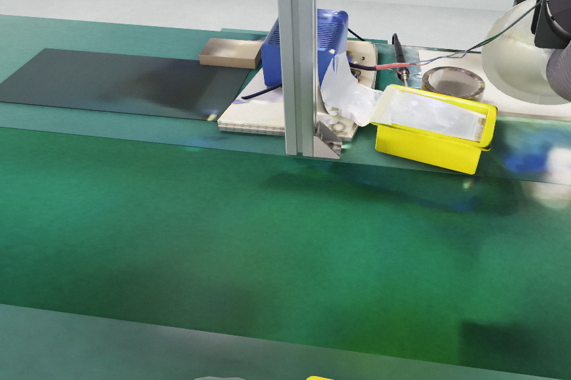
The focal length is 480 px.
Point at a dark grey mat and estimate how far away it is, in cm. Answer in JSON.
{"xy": [82, 89], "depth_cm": 79.6}
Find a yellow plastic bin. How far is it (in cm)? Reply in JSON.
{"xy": [392, 134], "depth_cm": 66.4}
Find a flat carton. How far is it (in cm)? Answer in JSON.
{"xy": [241, 52], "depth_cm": 86.6}
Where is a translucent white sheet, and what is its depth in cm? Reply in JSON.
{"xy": [334, 91], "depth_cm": 73.8}
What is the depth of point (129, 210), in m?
0.594
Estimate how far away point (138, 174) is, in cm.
64.4
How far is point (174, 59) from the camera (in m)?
0.879
